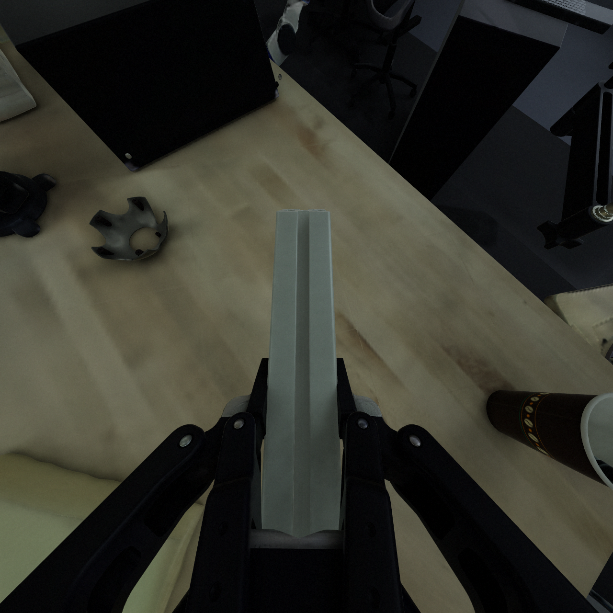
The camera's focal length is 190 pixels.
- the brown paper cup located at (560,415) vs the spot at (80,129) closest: the brown paper cup located at (560,415)
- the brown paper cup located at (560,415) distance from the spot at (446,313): 153 millimetres
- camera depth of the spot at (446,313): 302 millimetres
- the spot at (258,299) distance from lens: 297 millimetres
